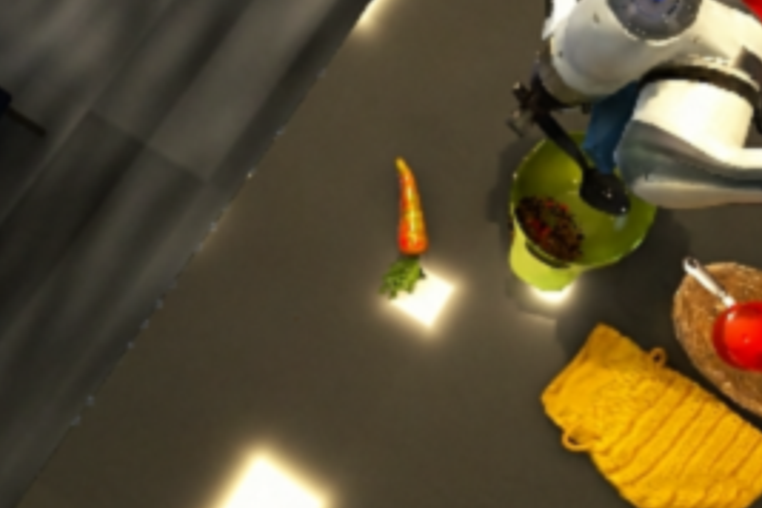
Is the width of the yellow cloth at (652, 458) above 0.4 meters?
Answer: No
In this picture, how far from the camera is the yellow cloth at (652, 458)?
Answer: 0.874 meters
